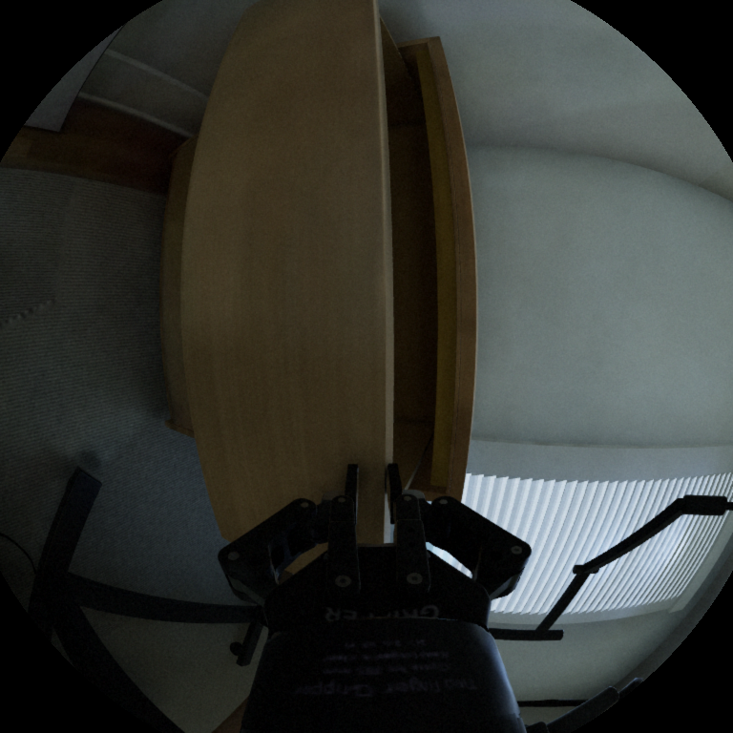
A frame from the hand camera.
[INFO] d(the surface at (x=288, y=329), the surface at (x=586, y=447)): 38 inches
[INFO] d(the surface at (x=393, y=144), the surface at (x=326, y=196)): 22 inches
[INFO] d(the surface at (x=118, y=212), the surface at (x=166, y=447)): 27 inches
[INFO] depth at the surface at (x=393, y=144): 21 inches
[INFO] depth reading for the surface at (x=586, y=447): 28 inches
